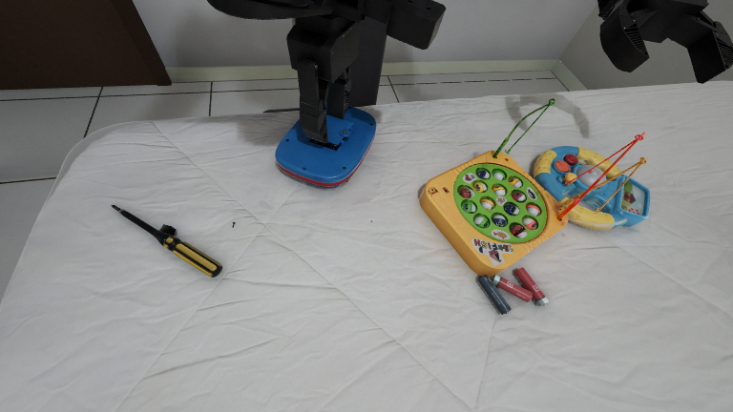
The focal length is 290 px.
<question>Estimate the real-world distance between the red fishing rod at 562,215 and the blue battery cover at 337,128.</question>
<answer>0.345 metres</answer>
<question>From this vantage point, how far off is the yellow fishing game at 500,244?</question>
<answer>0.383 metres</answer>
<question>From this vantage point, how far off is the dark blue battery at 494,293?</question>
<answer>0.363 metres</answer>
<question>Say the depth of the red fishing rod at 562,215.</question>
<answer>0.406 metres</answer>
<question>The blue battery cover at 337,128 — depth?</question>
<answer>0.448 metres</answer>
<question>So how far away from us is the point at 650,32 in this picture?</question>
<answer>0.391 metres</answer>
<question>Give me the depth of the point at 387,343.</question>
<answer>0.333 metres</answer>
<question>I'm checking: the point at 92,396 further than 0.5 metres from the camera? True or false?</question>
<answer>false</answer>
